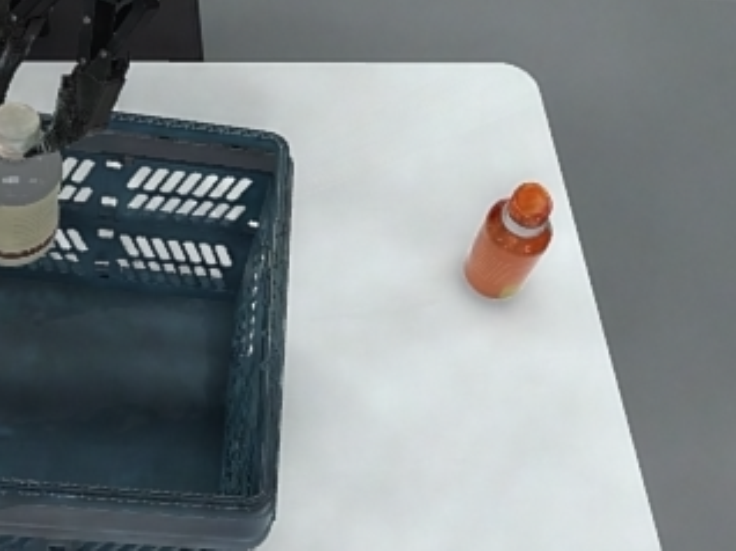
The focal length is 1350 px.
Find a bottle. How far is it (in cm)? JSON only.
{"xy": [512, 248], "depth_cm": 122.0}
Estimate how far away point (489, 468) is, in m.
1.188
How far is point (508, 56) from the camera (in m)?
2.552
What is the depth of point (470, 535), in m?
1.146
